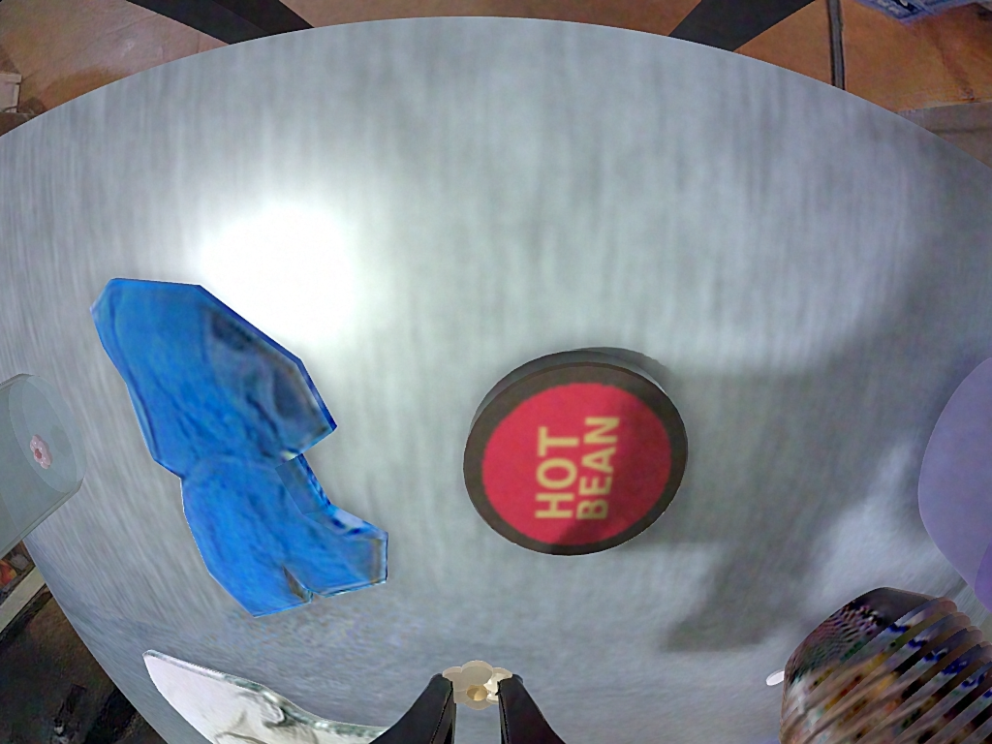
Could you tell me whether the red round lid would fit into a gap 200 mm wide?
Yes.
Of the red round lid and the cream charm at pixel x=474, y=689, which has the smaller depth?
The cream charm.
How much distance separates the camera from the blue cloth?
About 141 mm.
